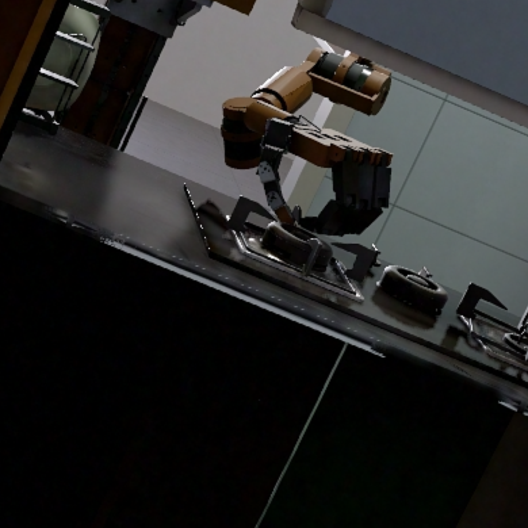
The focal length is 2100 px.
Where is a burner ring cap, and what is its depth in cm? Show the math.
Position in the image: (391, 270)
Edges: (385, 267), (448, 298)
Apparent size = sqrt((448 - 385)^2 + (298 - 267)^2) = 70 px
Physical size: about 10.7 cm
Depth = focal length * physical size / apparent size = 2100 * 10.7 / 70 = 321.0 cm
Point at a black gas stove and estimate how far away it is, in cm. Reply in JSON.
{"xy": [366, 302], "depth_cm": 313.9}
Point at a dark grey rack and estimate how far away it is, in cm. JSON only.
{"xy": [42, 125], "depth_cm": 336.7}
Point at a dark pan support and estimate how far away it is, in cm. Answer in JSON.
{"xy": [241, 214], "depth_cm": 317.8}
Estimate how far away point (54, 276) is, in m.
3.017
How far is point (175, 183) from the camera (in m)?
3.425
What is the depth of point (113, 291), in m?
3.026
